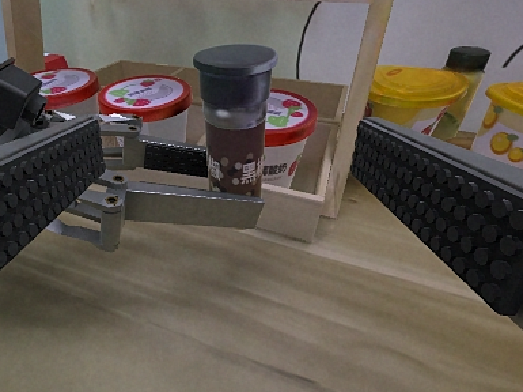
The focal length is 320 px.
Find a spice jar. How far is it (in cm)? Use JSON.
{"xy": [230, 149], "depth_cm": 17.5}
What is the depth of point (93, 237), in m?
0.167
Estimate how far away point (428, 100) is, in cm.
28.1
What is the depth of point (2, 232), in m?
0.065
